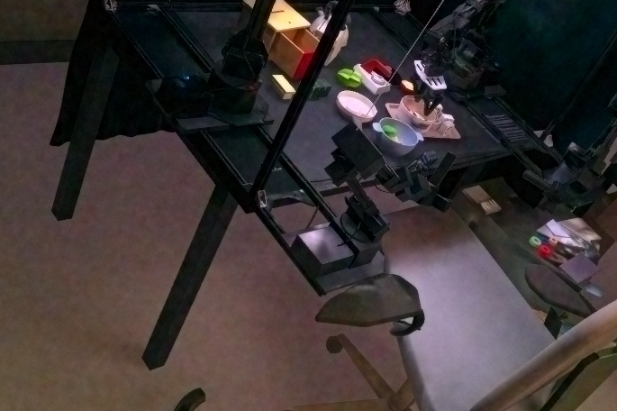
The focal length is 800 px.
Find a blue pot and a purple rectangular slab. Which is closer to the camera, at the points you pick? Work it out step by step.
Blue pot: at (394, 149), depth ≈ 215.5 cm
Purple rectangular slab: at (576, 268), depth ≈ 255.9 cm
Depths: 215.5 < 255.9
Closer: blue pot
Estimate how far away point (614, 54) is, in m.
2.430
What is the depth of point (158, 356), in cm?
224.8
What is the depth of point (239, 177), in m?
1.818
